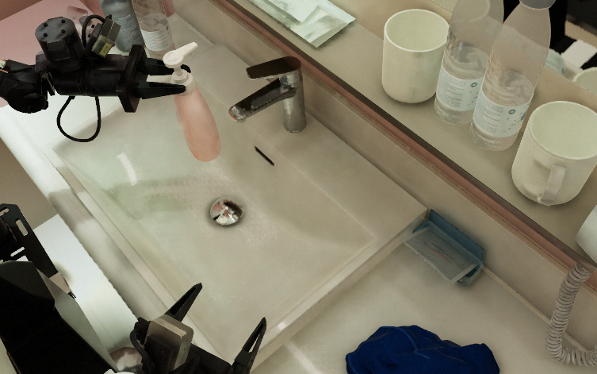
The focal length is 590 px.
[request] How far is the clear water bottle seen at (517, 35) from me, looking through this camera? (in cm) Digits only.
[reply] 59
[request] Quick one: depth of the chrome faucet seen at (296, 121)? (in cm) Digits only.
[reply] 108
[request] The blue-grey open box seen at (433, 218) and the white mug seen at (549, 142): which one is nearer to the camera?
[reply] white mug
